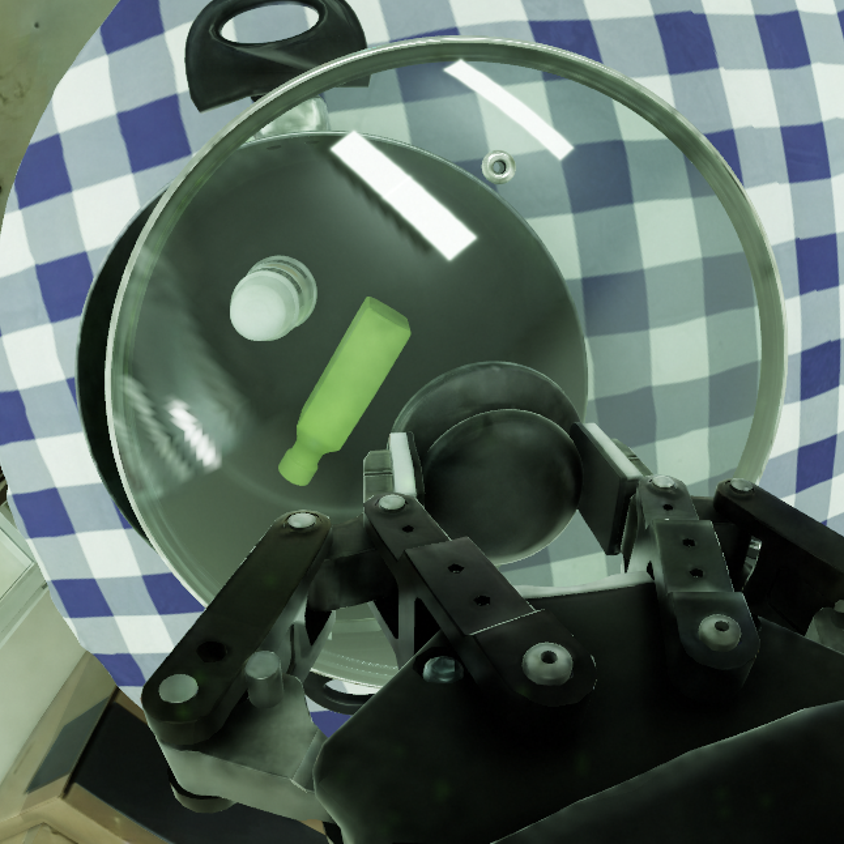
Prompt: From the gripper's perspective, how far above or below its aim is the black pot at (259, 75)?
Response: Up by 12.2 cm

Prompt: Where's the black pot at (259, 75) relative to the claw, left or right?
Response: Left

Prompt: How far ahead, along the approach direction, is the black pot at (259, 75) from the gripper fingers?
Response: Approximately 10.0 cm

